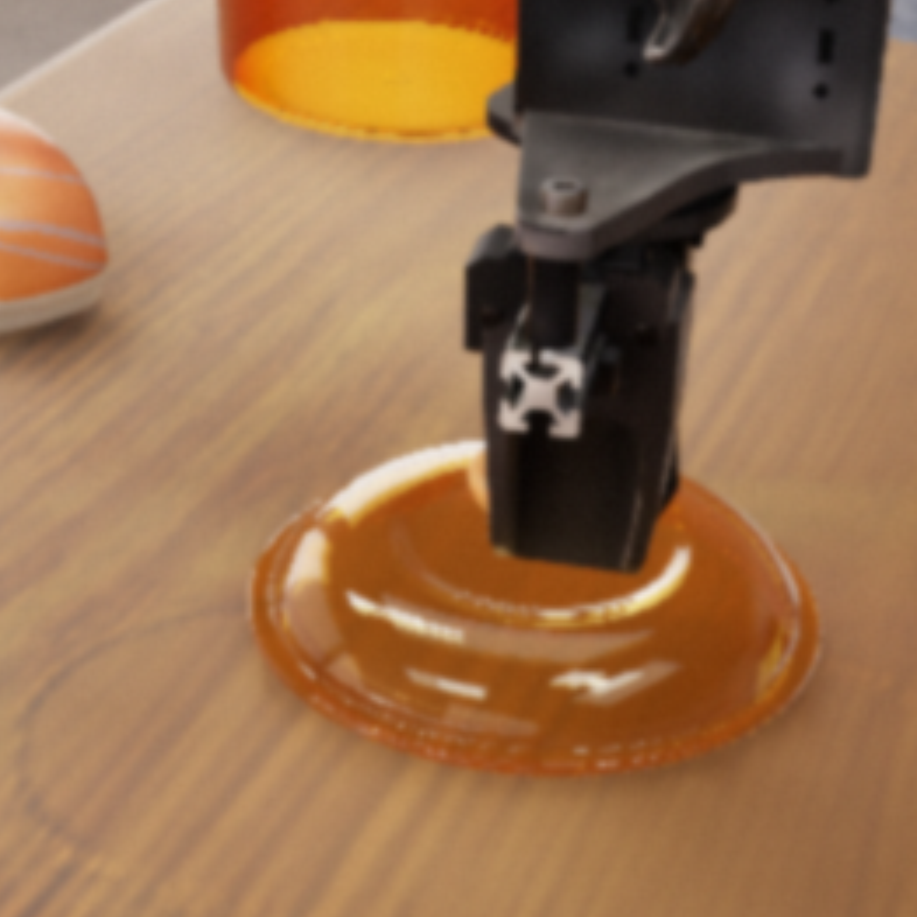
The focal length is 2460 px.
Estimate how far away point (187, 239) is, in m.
0.49
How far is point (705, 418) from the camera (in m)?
0.45
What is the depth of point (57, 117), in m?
0.54
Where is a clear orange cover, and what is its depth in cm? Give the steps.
Position in the image: (603, 670)
Endpoints: (252, 570), (815, 659)
Size in the image = √((815 − 252)² + (659 − 570)²) = 570 px
Actual size ≈ 8.7 cm
Distance = focal length × actual size ÷ size in the image = 2460 × 8.7 ÷ 570 = 37.5 cm
